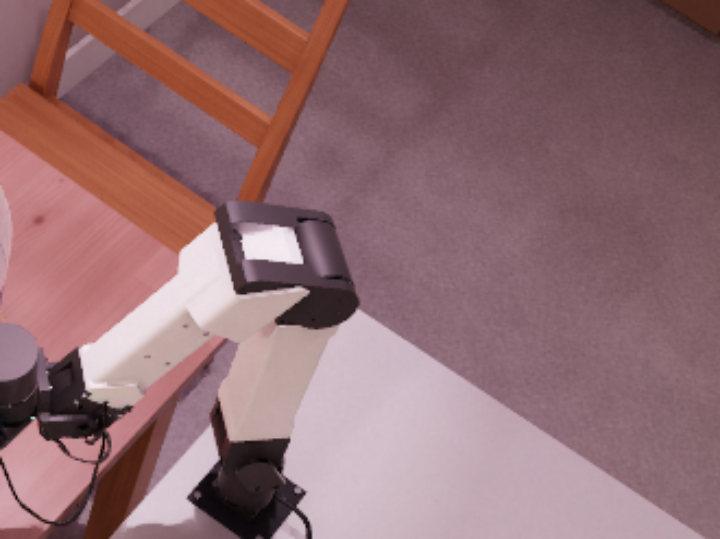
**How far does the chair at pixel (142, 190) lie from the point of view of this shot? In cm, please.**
218 cm

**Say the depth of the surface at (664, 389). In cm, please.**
282 cm

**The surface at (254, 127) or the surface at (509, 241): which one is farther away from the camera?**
The surface at (509, 241)

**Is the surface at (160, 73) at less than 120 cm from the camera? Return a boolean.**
False

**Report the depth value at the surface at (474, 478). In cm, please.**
163 cm

